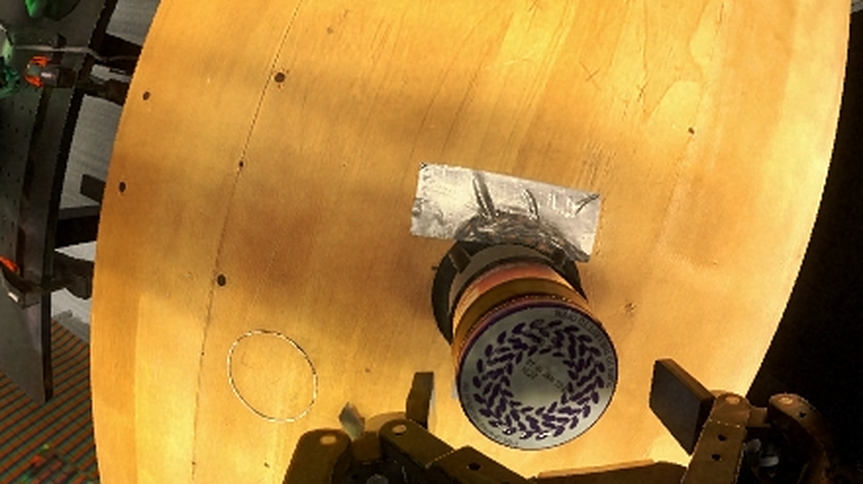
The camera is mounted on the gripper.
move to the point at column 228, row 49 in tool frame: 8.2 in left; 7.5 in up; 5.4 in forward.
shift to point the gripper at the black jar holder at pixel column 467, row 259: 1.0 in left; 1.2 in up.
the point at column 622, row 338 from gripper fingertips: 6.3 in.
